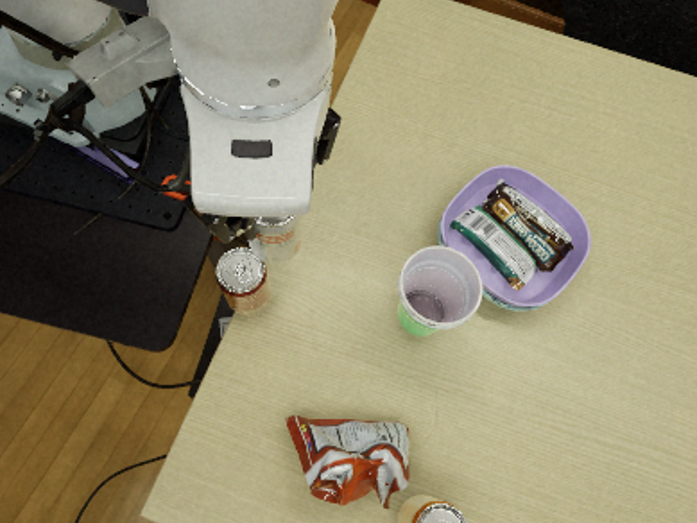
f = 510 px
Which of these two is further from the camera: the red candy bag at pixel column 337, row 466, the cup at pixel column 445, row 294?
Probably the cup.

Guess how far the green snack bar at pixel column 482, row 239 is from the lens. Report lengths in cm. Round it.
About 68 centimetres.

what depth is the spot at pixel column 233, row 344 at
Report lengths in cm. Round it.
The spot at pixel column 233, row 344 sits about 65 centimetres away.

